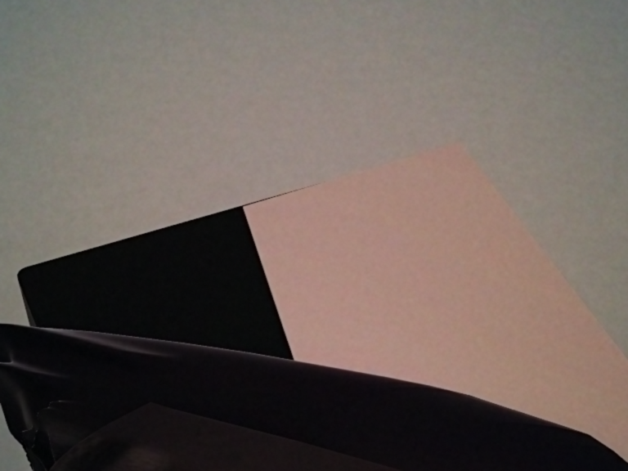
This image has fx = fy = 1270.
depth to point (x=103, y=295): 1.04 metres
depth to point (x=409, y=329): 1.00 metres
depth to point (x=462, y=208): 1.10 metres
